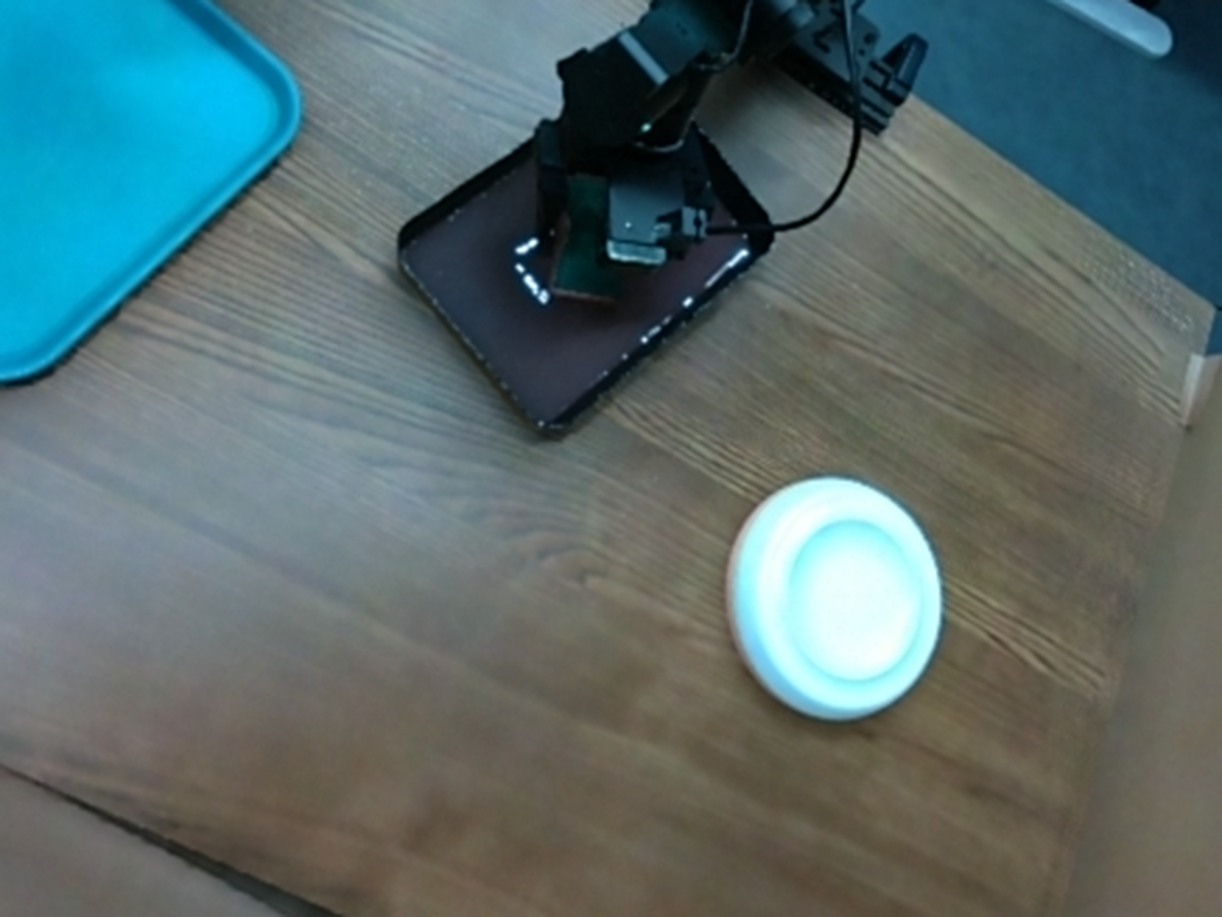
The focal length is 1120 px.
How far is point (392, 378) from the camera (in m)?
0.80
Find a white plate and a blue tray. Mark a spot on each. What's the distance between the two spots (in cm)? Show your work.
White plate: at (826, 549), depth ≈ 86.2 cm
Blue tray: at (32, 51), depth ≈ 76.1 cm
Offset across the image ≈ 66.2 cm
Depth offset = 86.2 − 76.1 = 10.1 cm
Distance = √(offset across the image² + depth offset²) = √(66.2² + 10.1²) = 67.0 cm
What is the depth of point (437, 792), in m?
0.75
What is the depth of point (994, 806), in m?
0.90
